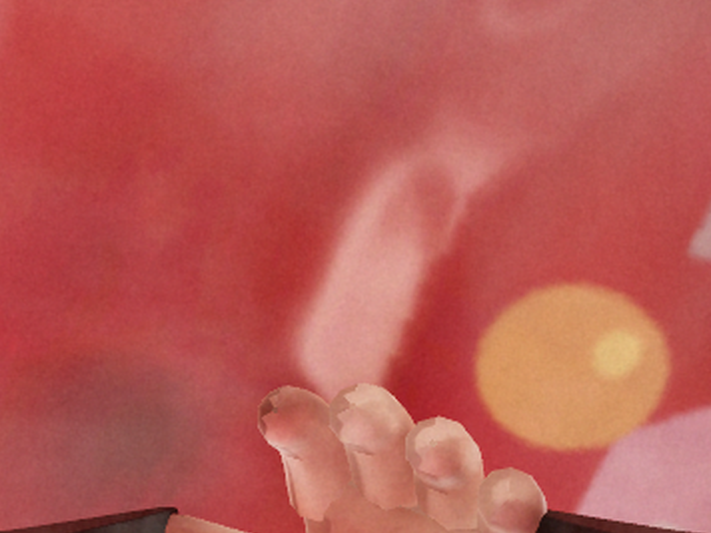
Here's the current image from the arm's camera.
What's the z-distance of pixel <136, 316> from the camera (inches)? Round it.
4 inches
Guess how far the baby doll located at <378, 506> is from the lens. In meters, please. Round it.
0.09 meters
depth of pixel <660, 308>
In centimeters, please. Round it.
12 centimeters
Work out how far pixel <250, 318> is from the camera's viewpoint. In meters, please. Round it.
0.12 meters
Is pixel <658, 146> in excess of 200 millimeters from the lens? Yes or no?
no
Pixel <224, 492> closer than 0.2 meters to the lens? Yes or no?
yes
